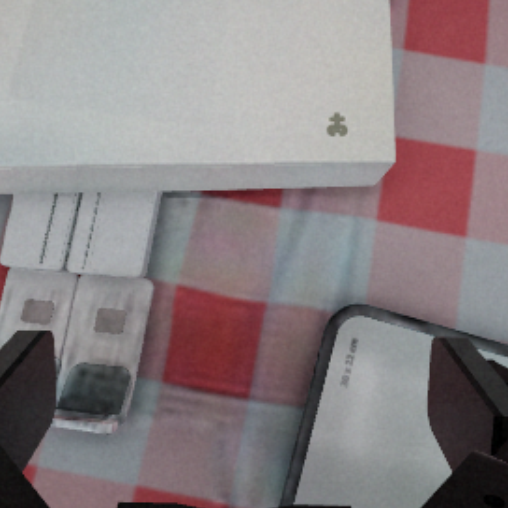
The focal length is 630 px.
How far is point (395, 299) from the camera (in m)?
0.272
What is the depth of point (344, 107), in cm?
22.7
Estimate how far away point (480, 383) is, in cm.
11.7
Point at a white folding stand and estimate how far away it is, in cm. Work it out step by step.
Location: (112, 273)
Endpoints: (58, 427), (86, 192)
Apparent size = √((86 - 58)² + (427 - 192)²) = 237 px
Physical size ≈ 9.4 cm
Distance from the camera = focal length · physical size / apparent size = 630 · 9.4 / 237 = 25.0 cm
